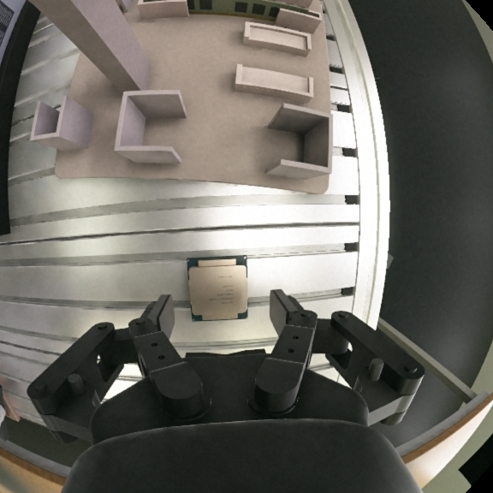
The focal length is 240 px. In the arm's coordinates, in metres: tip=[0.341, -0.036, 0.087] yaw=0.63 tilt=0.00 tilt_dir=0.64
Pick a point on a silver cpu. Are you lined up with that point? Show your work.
Silver cpu: at (214, 277)
Spot straight below the gripper: (220, 292)
Gap right in the picture ≈ -0.005 m
Gap up in the picture ≈ 0.012 m
Picture right, in the arm's axes = (cos(yaw), sin(yaw)) = (cos(0.63), sin(0.63)) = (0.808, 0.589)
Picture up, in the arm's axes = (-sin(yaw), cos(yaw)) = (-0.589, 0.808)
Move = gap right × picture right + gap up × picture up = -0.005 × (0.808, 0.589) + 0.012 × (-0.589, 0.808) = (-0.011, 0.007) m
Goal = tip + move = (0.341, -0.036) + (-0.011, 0.007) = (0.330, -0.029) m
Length of the move = √((-0.011)² + 0.007²) = 0.013 m
Lined up (within 0.02 m)? 0.013 < 0.02, so yes
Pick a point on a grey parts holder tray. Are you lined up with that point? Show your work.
Grey parts holder tray: at (268, 84)
Spot straight below the gripper: (220, 292)
Gap right in the picture ≈ 0.040 m
Gap up in the picture ≈ 0.153 m
Picture right, in the arm's axes = (cos(yaw), sin(yaw)) = (cos(0.63), sin(0.63)) = (0.808, 0.589)
Picture up, in the arm's axes = (-sin(yaw), cos(yaw)) = (-0.589, 0.808)
Move = gap right × picture right + gap up × picture up = 0.040 × (0.808, 0.589) + 0.153 × (-0.589, 0.808) = (-0.058, 0.147) m
Goal = tip + move = (0.341, -0.036) + (-0.058, 0.147) = (0.283, 0.111) m
Length of the move = √((-0.058)² + 0.147²) = 0.158 m
Lined up (within 0.02 m)? 0.158 ≥ 0.02, so no
